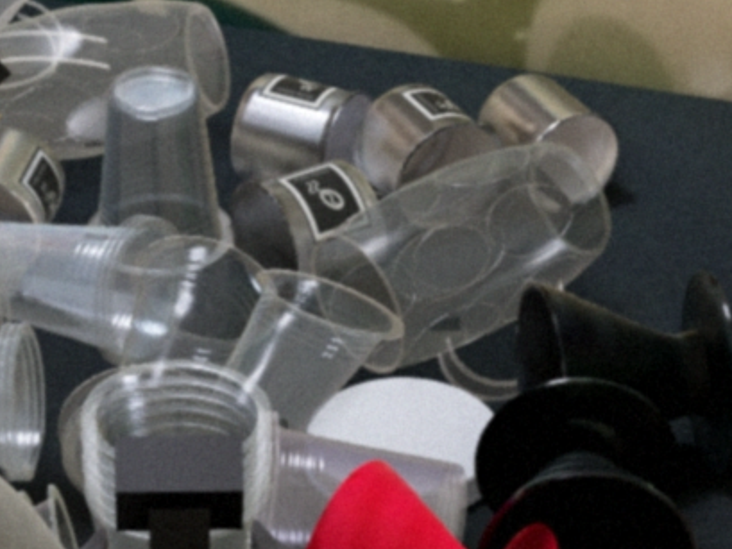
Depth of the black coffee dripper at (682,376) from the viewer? 1.63 m
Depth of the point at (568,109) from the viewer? 1.81 m
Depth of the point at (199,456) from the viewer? 1.27 m
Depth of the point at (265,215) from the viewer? 1.78 m
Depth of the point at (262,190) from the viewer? 1.77 m
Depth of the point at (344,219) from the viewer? 1.74 m
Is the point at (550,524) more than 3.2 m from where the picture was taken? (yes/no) No
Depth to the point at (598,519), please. 1.59 m
